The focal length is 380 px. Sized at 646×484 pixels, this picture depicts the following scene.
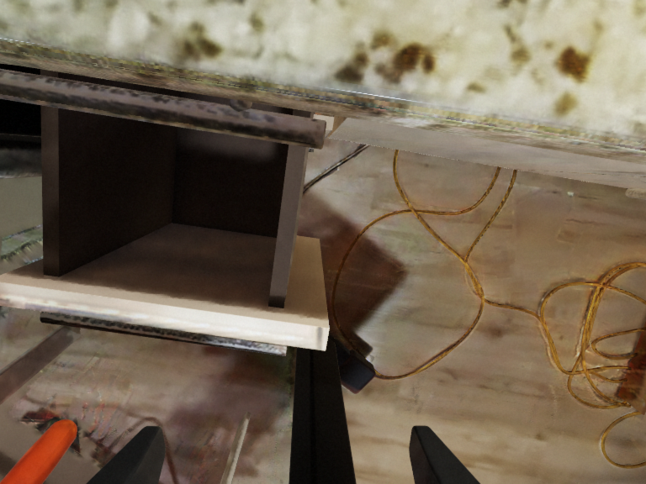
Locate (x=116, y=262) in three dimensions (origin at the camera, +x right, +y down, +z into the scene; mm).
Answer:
(-183, 18, 321)

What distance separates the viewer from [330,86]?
88mm

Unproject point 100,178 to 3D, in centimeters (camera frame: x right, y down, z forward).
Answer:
(-19.0, -5.4, 31.1)

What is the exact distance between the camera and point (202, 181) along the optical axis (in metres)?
0.490

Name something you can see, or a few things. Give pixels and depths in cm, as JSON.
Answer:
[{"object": "drawer", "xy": [208, 112], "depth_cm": 15.2}]

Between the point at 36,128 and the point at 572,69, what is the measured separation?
1.172 feet

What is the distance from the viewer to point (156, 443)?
0.094m

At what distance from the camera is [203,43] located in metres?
0.084

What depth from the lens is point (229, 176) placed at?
0.490 m

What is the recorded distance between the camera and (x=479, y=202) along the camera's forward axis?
0.958 m

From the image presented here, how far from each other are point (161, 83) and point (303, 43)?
0.038 metres

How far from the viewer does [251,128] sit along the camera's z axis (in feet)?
0.505

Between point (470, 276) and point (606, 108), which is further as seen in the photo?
point (470, 276)

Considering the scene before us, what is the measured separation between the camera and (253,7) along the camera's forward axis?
83 millimetres

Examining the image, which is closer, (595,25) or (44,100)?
(595,25)

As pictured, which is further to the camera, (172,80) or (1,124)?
(1,124)

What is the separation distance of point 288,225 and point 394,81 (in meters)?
0.189

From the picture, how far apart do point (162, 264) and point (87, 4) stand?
0.923ft
